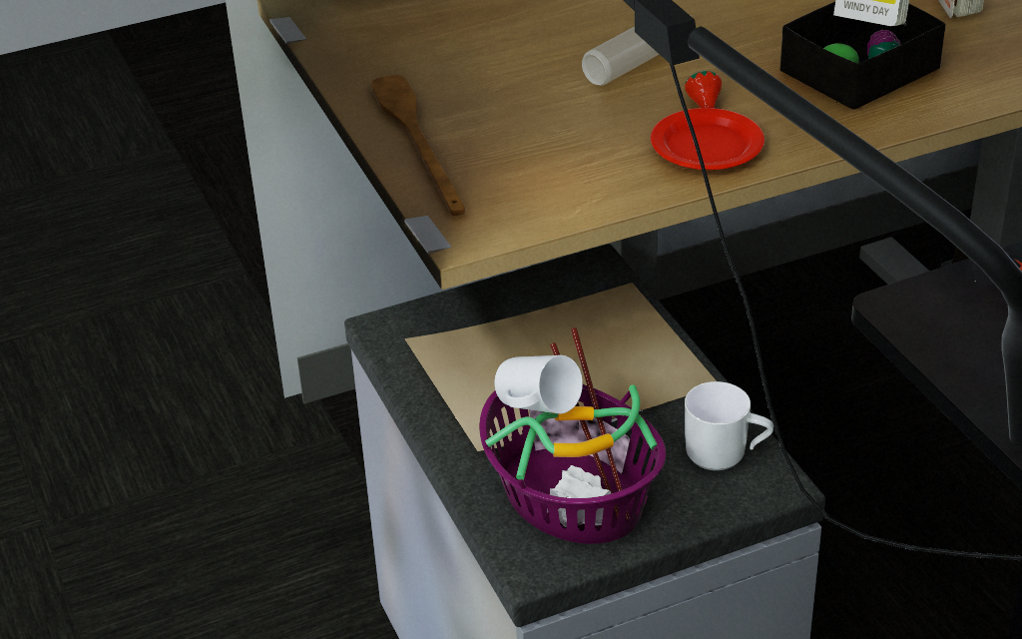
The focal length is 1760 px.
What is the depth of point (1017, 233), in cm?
285.5
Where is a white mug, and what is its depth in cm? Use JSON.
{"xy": [714, 437], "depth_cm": 196.4}
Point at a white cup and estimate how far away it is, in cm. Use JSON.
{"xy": [547, 382], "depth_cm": 197.8}
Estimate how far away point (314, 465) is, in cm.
287.3
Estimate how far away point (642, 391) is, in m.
2.112
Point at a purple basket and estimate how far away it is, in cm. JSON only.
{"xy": [533, 483], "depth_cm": 199.3}
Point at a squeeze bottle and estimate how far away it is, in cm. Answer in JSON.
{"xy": [615, 59], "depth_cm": 225.8}
